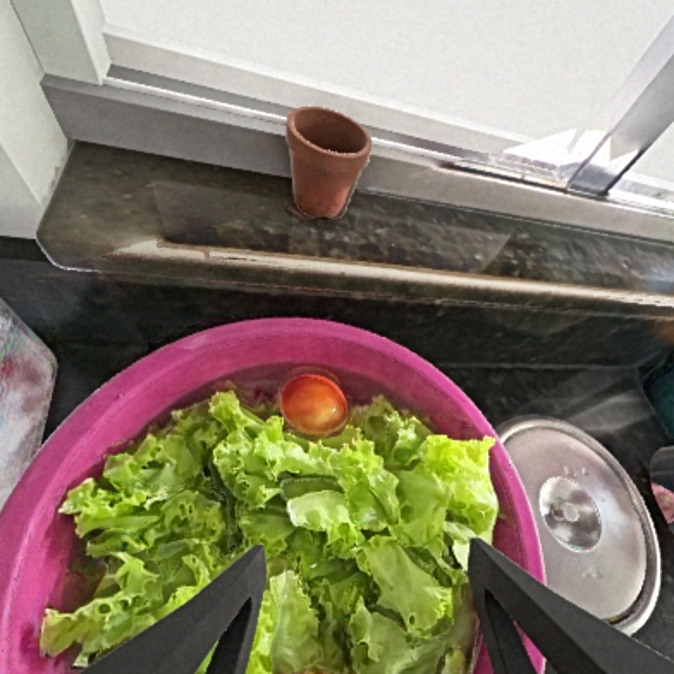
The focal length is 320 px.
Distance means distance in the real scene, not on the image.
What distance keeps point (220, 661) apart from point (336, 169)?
0.242 metres

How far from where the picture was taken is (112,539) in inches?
6.64

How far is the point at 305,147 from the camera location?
22.3 centimetres

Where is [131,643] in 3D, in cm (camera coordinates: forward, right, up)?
(5.2, -3.8, -5.9)

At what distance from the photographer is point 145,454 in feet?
0.639

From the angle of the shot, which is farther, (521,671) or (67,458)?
(67,458)

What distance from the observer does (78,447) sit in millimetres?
179

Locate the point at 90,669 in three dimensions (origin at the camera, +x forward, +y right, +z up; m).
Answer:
(0.047, -0.041, -0.058)

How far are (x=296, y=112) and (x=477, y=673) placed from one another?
37.2cm

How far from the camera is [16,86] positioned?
0.711 feet

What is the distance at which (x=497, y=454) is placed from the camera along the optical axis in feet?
0.716

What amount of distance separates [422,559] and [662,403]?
432mm

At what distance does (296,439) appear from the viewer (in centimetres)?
22.9

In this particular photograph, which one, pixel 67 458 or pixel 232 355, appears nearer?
pixel 67 458

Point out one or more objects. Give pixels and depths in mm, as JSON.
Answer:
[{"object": "green lettuce leaves", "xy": [313, 508], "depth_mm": 180}, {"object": "orange red tomato", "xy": [318, 413], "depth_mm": 232}]

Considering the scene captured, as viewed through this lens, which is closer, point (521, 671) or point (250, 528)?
point (521, 671)

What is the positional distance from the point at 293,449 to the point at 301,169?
0.182 m

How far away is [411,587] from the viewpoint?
16.3cm
